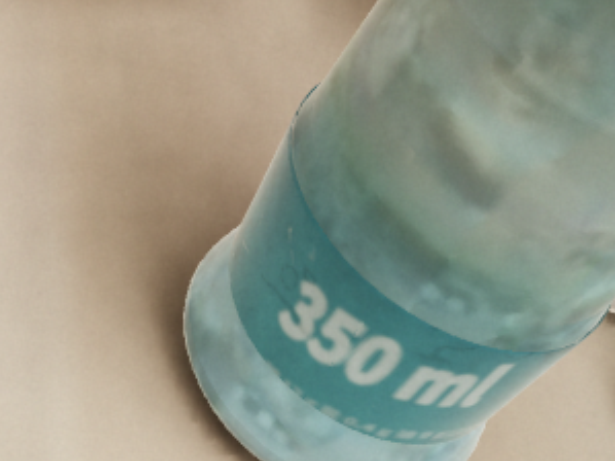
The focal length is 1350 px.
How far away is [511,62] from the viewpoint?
0.648 ft

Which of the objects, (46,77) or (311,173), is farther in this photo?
(46,77)

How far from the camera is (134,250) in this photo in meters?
0.289

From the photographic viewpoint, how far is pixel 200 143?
0.320m

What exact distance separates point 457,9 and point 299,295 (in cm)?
6.3

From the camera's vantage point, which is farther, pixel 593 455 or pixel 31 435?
pixel 593 455

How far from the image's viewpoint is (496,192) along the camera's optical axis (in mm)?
209

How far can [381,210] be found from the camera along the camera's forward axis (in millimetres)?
221

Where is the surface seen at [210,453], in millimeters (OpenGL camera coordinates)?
(-19, -43, -264)

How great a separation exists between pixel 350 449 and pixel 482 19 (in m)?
0.093

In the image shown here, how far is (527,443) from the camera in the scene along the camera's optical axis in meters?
0.304

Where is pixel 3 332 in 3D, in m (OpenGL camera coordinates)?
(-0.059, -0.020, -0.261)

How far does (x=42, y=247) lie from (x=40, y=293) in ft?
0.039

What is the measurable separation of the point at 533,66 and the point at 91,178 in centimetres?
13.0

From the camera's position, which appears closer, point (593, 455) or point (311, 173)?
point (311, 173)

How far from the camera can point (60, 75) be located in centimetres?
31.4

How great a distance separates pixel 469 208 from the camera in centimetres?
21.2

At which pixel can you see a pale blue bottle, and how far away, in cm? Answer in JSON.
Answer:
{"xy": [398, 260], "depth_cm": 22.3}
